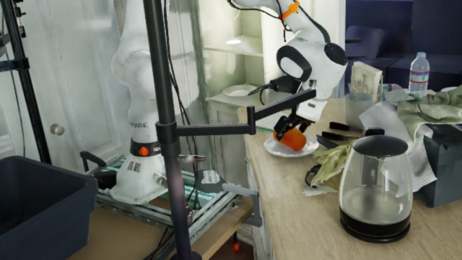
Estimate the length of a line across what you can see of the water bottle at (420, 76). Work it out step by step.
Physical size ≈ 6.4 cm
Opposite edges: (410, 75), (428, 77)
Size in pixels = √((428 - 410)² + (77 - 75)²) = 18 px
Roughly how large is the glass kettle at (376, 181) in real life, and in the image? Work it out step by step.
Physical size ≈ 23.6 cm
Opposite edges: (373, 236), (379, 127)
Size in pixels = √((379 - 373)² + (236 - 127)²) = 109 px
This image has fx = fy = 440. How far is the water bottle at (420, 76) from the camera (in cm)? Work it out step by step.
Distance from the camera = focal length × physical size / size in pixels = 440 × 6.4 / 18 = 156.4 cm
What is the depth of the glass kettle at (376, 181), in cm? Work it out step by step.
Distance from the camera = focal length × physical size / size in pixels = 440 × 23.6 / 109 = 95.3 cm
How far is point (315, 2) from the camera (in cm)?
189.6
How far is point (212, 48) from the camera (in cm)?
199.0
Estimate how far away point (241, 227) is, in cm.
230.8
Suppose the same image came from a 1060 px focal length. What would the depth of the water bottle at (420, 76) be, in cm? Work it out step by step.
Distance from the camera = focal length × physical size / size in pixels = 1060 × 6.4 / 18 = 376.9 cm
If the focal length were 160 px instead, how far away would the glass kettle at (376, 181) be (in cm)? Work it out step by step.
Distance from the camera = focal length × physical size / size in pixels = 160 × 23.6 / 109 = 34.6 cm
